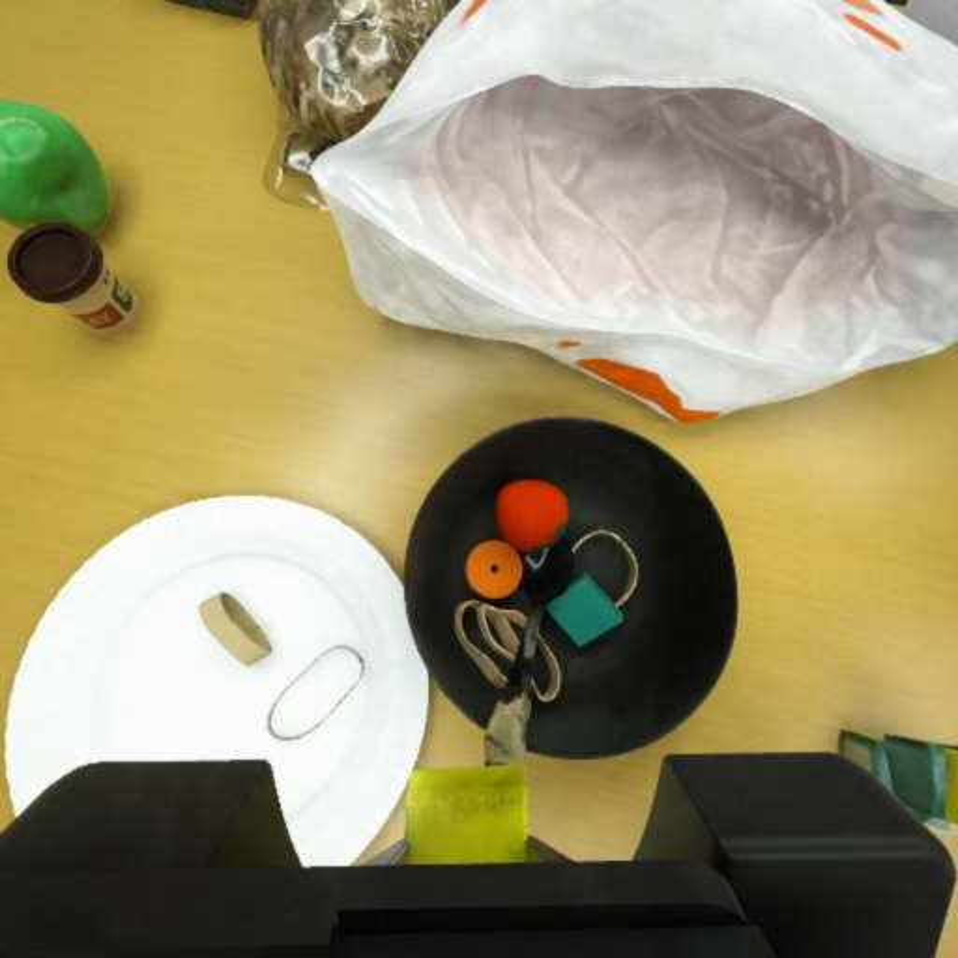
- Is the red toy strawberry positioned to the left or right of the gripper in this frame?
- right
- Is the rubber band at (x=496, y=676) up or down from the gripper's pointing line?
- down
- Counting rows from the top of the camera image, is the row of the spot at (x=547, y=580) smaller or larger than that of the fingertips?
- smaller
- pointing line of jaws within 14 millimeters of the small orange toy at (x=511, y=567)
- no
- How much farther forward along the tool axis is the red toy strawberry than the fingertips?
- 151 millimeters
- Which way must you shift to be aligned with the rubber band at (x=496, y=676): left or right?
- right
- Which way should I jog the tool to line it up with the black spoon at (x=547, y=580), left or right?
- right
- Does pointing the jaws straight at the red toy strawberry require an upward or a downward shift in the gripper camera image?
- up
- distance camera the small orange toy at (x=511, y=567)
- 296 millimeters
